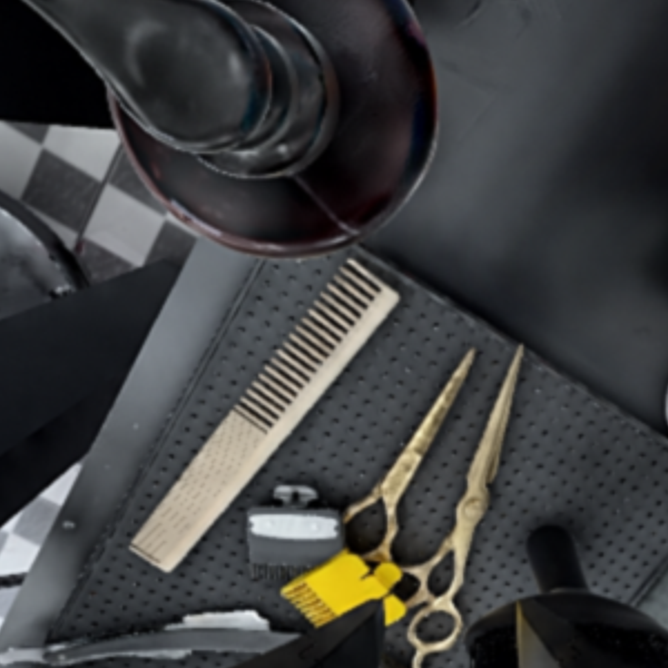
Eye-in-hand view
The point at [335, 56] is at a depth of 14.5 centimeters.
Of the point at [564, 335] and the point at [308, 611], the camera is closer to the point at [564, 335].
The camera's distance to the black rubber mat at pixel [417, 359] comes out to 30.7 centimeters.
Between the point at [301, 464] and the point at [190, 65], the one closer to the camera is the point at [190, 65].
